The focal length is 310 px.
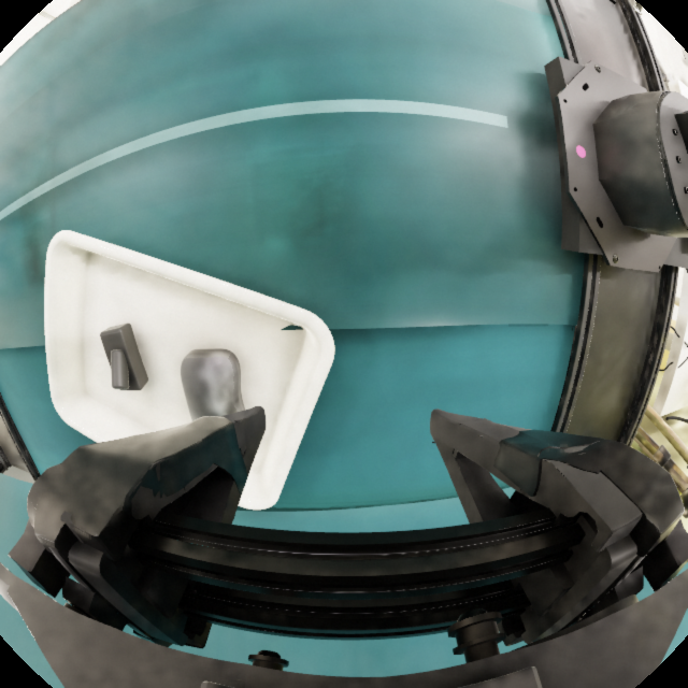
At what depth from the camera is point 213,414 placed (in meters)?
0.250

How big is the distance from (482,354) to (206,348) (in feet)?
0.825

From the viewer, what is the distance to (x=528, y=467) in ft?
0.190

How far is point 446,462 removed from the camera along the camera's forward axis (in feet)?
0.352

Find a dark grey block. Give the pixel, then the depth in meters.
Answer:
(120,354), 0.240 meters

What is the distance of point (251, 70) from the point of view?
0.181 metres

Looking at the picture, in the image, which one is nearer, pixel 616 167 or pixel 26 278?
pixel 616 167

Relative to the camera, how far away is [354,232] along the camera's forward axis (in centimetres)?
23.4

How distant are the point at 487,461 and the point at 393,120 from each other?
24.4 cm

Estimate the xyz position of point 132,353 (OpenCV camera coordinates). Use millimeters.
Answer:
(-203, 9, 251)

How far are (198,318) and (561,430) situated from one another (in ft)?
1.336

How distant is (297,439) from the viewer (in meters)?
0.248

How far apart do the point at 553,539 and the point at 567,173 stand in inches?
10.18

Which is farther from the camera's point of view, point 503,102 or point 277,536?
point 503,102

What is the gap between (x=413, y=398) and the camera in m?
0.289

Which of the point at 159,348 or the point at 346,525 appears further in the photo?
the point at 346,525

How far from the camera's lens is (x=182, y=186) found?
216 millimetres

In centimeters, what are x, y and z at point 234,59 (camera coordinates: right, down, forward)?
(-9.4, -24.4, 17.5)
